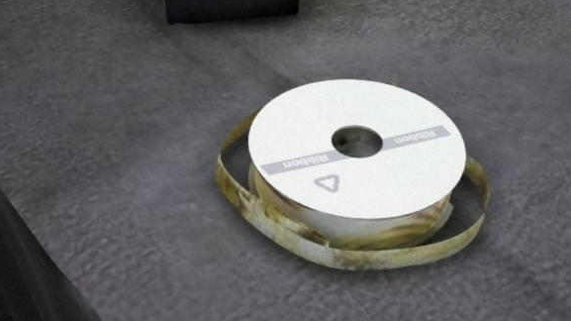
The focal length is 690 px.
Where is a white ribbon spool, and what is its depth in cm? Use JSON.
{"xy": [369, 151], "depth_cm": 28.0}
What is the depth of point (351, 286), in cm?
23.7
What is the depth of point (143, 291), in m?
0.23
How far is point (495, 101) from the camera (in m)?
0.32
